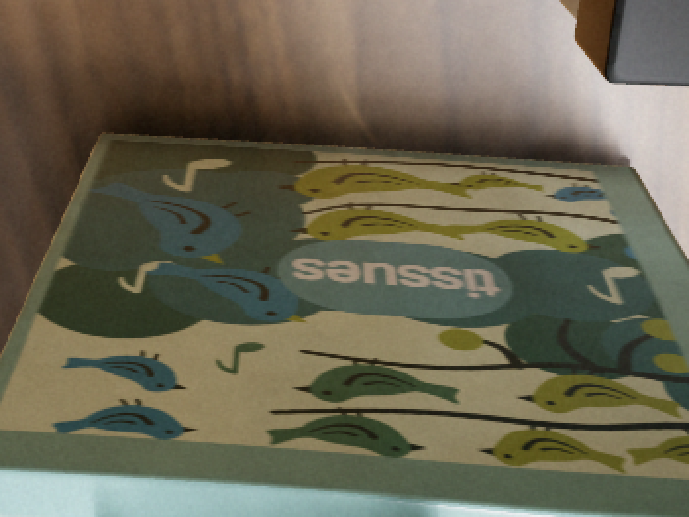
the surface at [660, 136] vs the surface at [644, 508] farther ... The surface at [660, 136]
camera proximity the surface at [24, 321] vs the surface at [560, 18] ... The surface at [24, 321]
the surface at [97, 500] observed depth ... 15.8 cm
